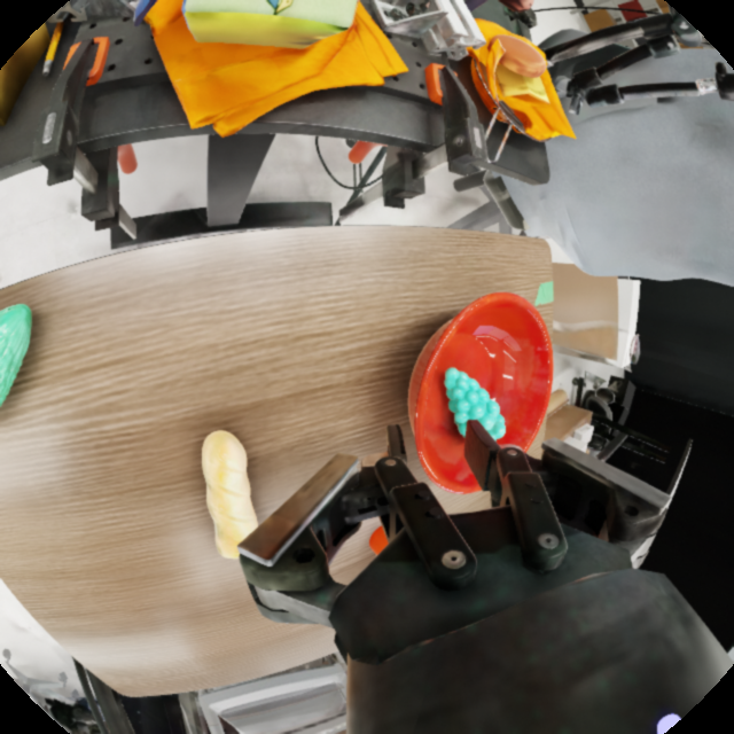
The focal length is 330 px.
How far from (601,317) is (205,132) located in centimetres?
155.4

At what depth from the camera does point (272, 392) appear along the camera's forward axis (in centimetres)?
20.5

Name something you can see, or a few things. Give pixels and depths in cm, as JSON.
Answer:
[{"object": "yellow bread roll", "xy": [224, 471], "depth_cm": 17.1}, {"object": "teal grapes", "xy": [478, 398], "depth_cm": 25.1}, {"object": "bar clamp", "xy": [61, 168], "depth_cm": 9.4}]

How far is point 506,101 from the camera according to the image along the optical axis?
9.29 inches

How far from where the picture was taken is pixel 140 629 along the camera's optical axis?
17.6cm

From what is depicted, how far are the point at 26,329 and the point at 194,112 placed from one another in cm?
15.3

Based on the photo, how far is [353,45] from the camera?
0.492 ft

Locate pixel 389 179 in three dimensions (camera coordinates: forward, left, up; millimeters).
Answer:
(269, -21, 175)

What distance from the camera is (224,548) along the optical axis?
185mm

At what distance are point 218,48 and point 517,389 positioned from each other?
1.193 feet

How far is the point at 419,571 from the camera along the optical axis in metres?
0.07

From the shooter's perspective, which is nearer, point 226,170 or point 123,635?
point 123,635

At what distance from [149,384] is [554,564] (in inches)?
8.28

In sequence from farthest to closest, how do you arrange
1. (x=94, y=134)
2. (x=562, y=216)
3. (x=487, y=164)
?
1. (x=562, y=216)
2. (x=487, y=164)
3. (x=94, y=134)

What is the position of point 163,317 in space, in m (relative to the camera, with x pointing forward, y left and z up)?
(0.164, 0.120, 0.029)

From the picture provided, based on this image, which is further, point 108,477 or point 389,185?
point 389,185

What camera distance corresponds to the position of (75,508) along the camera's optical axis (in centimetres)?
14.7

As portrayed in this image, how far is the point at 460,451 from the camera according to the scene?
0.900 feet
